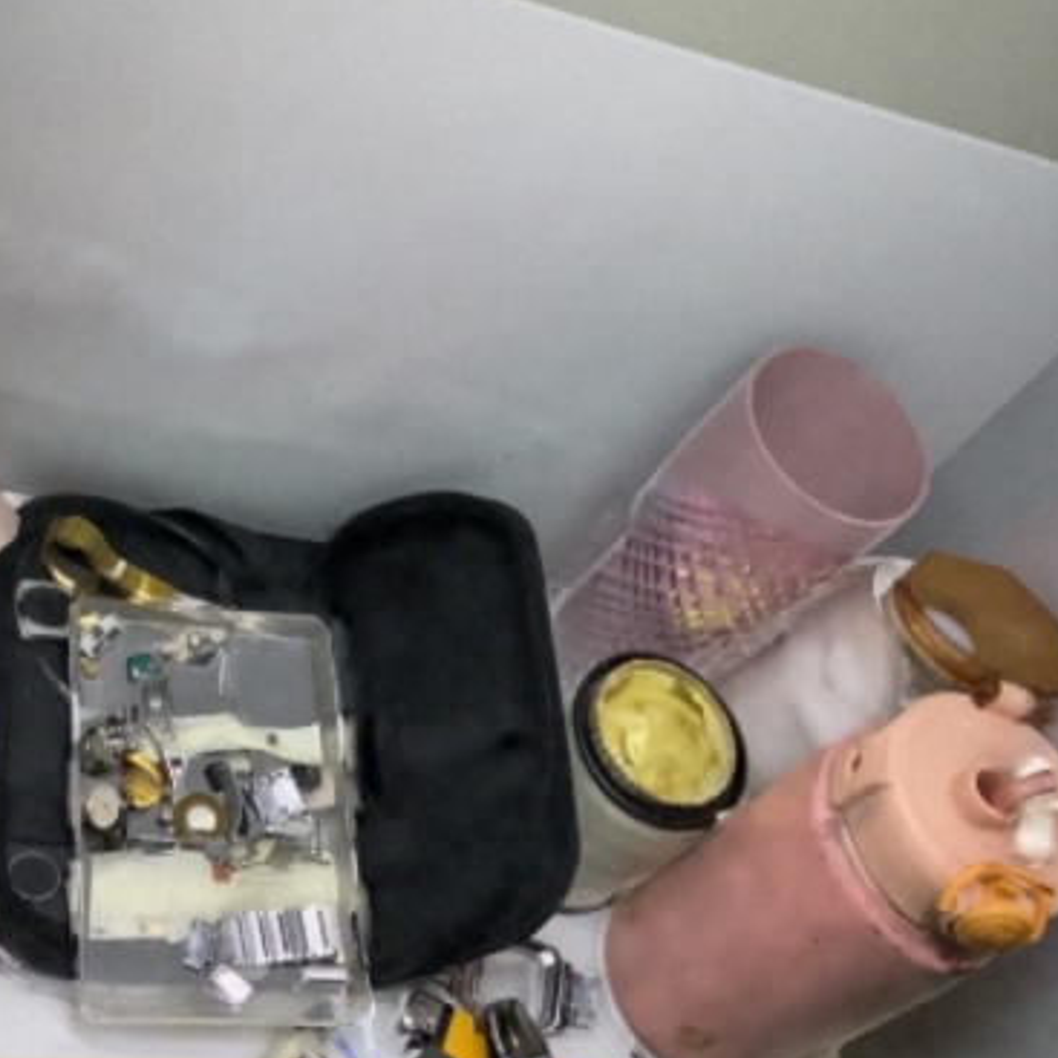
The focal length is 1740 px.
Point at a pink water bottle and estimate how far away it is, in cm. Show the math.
Pixel: (768, 964)
Edges: (708, 830), (842, 1043)
Size in the image = √((842 − 708)² + (1043 − 830)²) = 252 px
Real size ≈ 9.2 cm
Distance from the camera = focal length × real size ÷ size in the image = 1740 × 9.2 ÷ 252 = 63.5 cm
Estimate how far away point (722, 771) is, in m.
0.664
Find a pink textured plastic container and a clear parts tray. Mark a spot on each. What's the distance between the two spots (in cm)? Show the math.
Pink textured plastic container: pixel (704, 526), depth ≈ 64.0 cm
Clear parts tray: pixel (278, 655), depth ≈ 71.3 cm
Offset in the image plane ≈ 16.9 cm
Depth offset = 71.3 − 64.0 = 7.3 cm
Distance = √(offset in the image plane² + depth offset²) = √(16.9² + 7.3²) = 18.4 cm
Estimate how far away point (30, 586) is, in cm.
68.8
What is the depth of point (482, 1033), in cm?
65.9
